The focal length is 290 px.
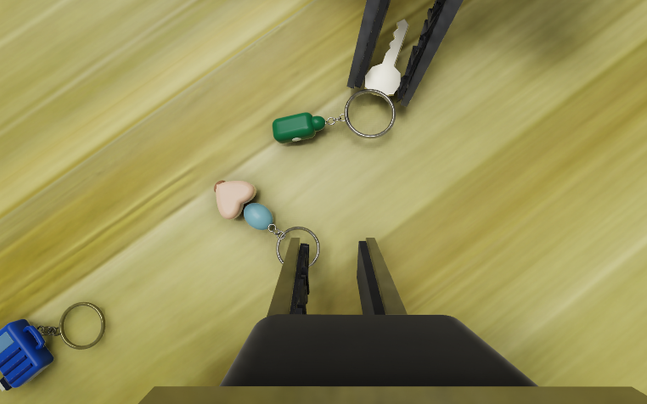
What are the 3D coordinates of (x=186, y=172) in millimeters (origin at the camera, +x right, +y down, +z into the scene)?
(-77, -16, 162)

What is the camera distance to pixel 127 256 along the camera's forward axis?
158mm

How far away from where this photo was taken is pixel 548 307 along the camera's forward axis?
6.10 inches

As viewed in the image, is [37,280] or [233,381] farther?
[37,280]

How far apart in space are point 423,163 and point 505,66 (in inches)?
2.93

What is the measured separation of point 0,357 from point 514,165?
0.937 ft

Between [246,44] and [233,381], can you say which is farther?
[246,44]

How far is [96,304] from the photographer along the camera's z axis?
0.156m

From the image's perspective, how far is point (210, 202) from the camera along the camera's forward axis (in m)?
0.161

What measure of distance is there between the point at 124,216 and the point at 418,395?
0.185m

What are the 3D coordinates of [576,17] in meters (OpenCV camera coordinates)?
(0.147, -0.107, 0.169)

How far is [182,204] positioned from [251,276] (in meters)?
0.055

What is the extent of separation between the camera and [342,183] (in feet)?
0.529

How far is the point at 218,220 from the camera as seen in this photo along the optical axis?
160 millimetres

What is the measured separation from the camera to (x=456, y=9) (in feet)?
0.385

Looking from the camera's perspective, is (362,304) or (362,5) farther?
(362,5)

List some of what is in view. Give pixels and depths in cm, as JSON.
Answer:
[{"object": "blue charm", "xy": [29, 343], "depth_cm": 14.8}, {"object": "green keychain charm", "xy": [287, 124], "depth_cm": 15.2}]

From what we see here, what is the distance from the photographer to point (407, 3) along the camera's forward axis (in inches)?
6.69
